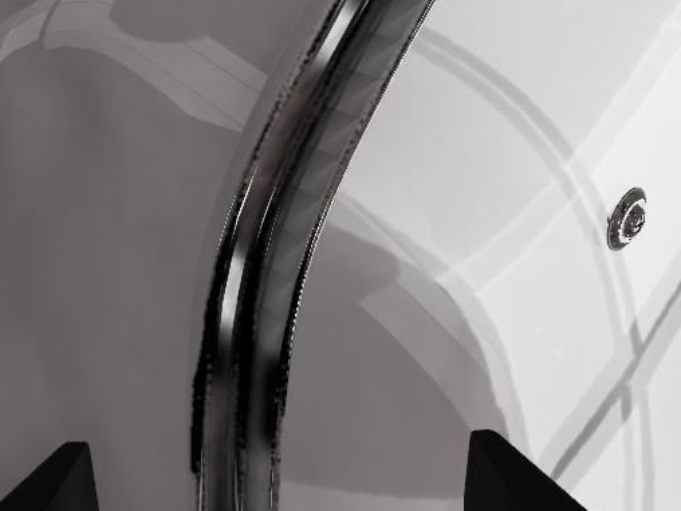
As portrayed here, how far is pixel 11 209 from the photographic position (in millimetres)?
148

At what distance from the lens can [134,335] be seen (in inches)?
6.69

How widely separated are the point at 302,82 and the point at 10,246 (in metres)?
0.083

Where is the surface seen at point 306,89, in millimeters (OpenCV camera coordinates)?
(-4, -19, 89)

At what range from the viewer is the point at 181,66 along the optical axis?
0.185 meters

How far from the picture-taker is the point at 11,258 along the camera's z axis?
14.6cm

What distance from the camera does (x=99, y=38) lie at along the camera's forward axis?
16.5cm

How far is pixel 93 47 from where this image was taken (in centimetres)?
16.4

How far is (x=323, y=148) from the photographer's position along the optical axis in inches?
3.55

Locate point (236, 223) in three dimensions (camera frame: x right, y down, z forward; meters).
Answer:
(-0.012, -0.004, 0.090)

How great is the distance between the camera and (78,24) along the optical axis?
159mm

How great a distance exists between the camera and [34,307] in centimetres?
14.8

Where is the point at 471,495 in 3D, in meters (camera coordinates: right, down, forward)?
(0.017, 0.030, 0.108)
